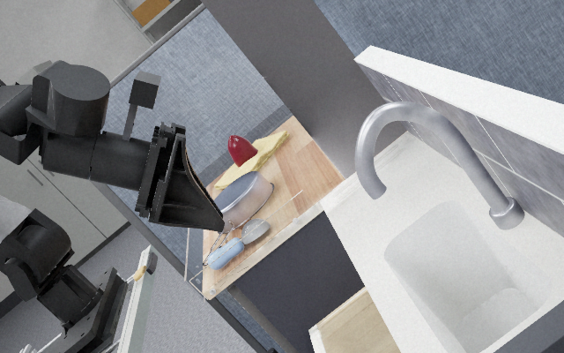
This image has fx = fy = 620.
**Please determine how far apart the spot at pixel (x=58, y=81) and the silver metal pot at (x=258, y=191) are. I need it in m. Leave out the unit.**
0.285

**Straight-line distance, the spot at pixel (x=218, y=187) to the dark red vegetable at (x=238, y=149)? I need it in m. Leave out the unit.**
0.073

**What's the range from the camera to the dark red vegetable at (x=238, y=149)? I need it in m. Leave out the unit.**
0.959

